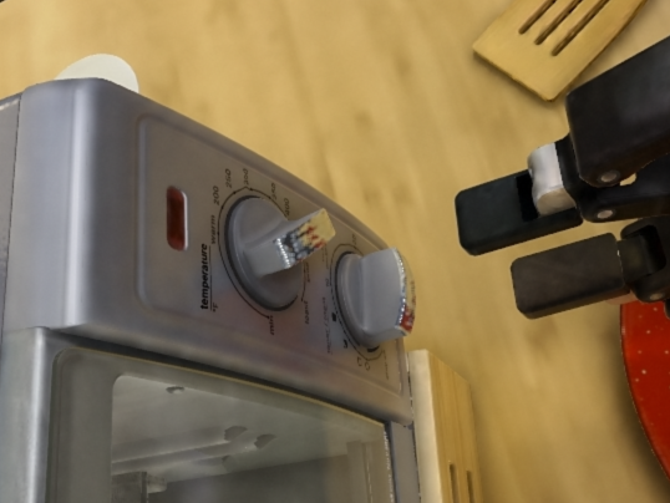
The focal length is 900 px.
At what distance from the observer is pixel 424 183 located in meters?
0.473

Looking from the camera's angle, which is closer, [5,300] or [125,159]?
[5,300]

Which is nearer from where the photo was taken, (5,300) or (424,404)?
(5,300)

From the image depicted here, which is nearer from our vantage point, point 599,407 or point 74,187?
point 74,187

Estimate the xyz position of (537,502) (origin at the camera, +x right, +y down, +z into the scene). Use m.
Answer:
(0.087, 0.108, 0.397)

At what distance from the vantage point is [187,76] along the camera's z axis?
0.568 metres

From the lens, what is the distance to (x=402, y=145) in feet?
1.594

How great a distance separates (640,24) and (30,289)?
13.69 inches

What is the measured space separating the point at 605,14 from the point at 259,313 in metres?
0.279

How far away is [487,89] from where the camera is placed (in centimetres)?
47.7

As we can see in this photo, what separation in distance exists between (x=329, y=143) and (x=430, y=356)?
0.174 m

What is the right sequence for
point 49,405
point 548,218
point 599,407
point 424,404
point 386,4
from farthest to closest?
point 386,4
point 599,407
point 424,404
point 548,218
point 49,405

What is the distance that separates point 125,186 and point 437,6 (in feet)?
1.018

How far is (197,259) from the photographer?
0.260 meters

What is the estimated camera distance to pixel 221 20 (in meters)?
0.573

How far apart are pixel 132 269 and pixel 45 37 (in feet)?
1.499

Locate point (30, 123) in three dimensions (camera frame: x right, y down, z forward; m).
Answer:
(-0.084, -0.035, 0.245)

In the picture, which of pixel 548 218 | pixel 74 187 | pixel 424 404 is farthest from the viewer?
pixel 424 404

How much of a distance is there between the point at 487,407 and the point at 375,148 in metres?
0.155

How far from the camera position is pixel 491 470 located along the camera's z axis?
1.343 ft

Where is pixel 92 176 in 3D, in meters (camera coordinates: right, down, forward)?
(-0.065, -0.020, 0.240)

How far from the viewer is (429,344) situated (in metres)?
0.441

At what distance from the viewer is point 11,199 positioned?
23.7 cm
